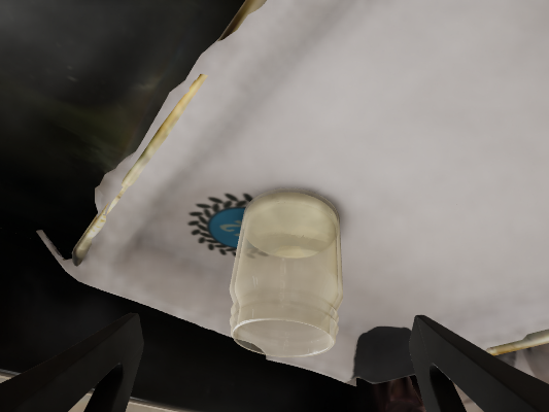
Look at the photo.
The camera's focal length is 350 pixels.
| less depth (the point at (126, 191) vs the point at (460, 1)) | The point at (460, 1). |
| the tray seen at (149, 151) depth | 145 mm. |
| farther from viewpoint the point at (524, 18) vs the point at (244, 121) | The point at (244, 121). |
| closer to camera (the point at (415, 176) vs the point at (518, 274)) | The point at (415, 176). |
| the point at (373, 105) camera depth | 156 mm. |
